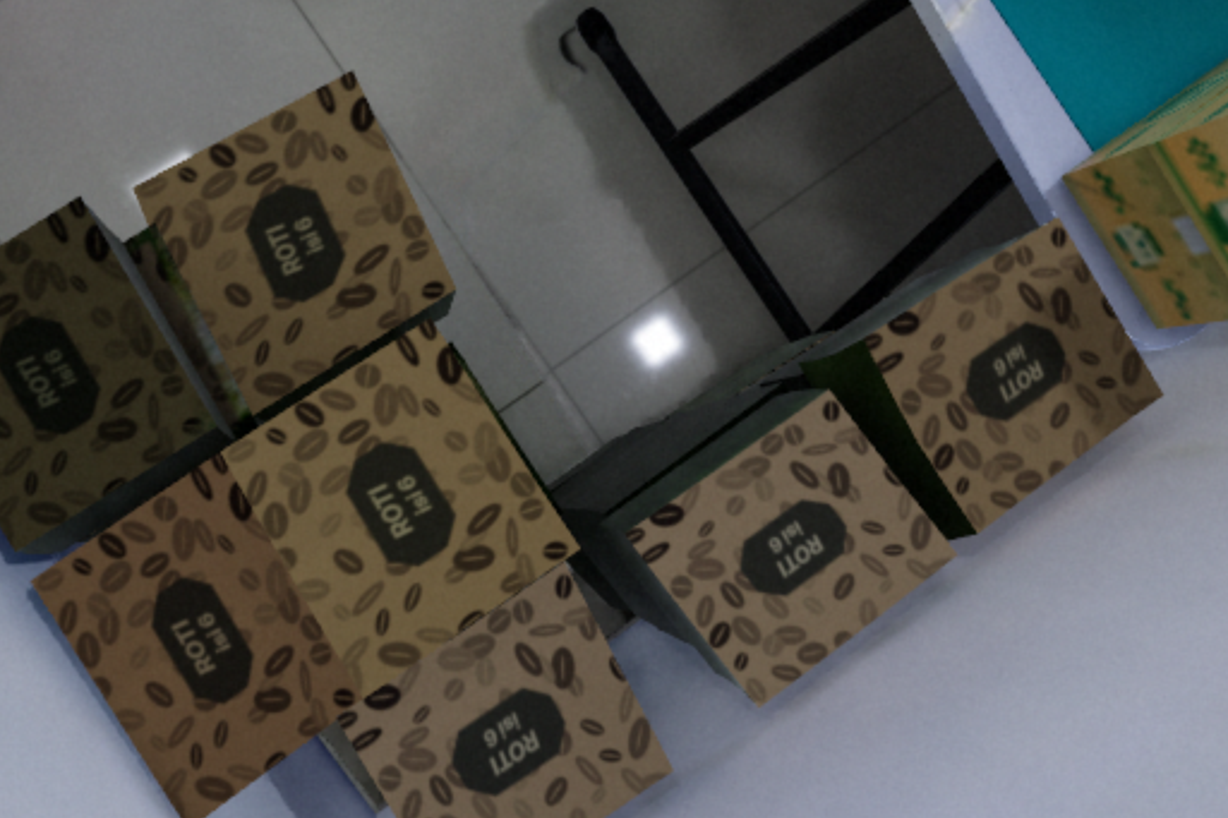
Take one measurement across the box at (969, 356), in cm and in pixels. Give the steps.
Real size ≈ 13.6 cm
Endpoints: (922, 283), (1050, 479)
Size in pixels = √((1050 − 922)² + (479 − 283)²) = 234 px
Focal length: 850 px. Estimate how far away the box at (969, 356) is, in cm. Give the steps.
Depth = focal length × real size / size in pixels = 850 × 13.6 / 234 = 49.4 cm
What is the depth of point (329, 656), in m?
0.438
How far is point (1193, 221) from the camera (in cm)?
49.5
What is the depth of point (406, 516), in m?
0.440
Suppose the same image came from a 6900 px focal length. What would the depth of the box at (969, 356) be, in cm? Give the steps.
Depth = focal length × real size / size in pixels = 6900 × 13.6 / 234 = 401.0 cm
